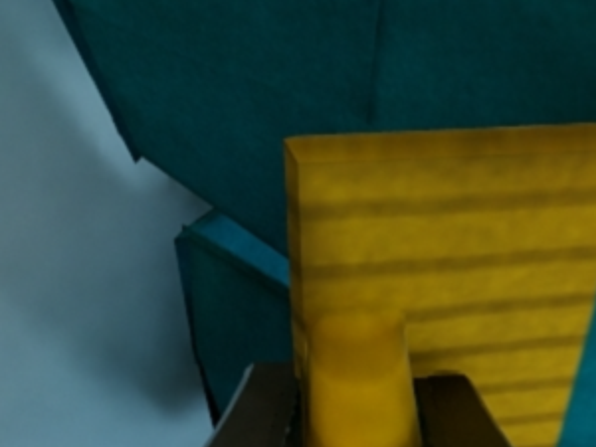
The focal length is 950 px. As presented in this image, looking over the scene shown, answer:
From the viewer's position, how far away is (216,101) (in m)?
0.208

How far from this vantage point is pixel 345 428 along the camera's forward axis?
0.305ft

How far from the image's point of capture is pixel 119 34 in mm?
214

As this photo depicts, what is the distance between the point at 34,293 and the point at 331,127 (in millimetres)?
167

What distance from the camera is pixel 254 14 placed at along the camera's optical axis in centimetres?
17.8

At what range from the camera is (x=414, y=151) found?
8.6 cm

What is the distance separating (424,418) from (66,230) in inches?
9.11

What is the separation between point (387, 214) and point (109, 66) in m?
0.154

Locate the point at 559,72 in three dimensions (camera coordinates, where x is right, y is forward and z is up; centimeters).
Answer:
(3.7, 13.3, 2.1)

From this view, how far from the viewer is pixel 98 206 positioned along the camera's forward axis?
0.312 metres

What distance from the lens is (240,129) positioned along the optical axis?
211mm

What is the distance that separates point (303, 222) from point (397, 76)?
0.253 feet

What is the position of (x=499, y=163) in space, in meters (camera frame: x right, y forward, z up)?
(0.019, 0.086, 0.006)

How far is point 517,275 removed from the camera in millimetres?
96

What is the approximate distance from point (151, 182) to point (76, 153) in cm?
3.2

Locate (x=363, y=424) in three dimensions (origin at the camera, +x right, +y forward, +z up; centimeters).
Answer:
(0.6, 9.3, -2.0)

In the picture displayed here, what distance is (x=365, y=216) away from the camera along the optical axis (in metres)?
0.090
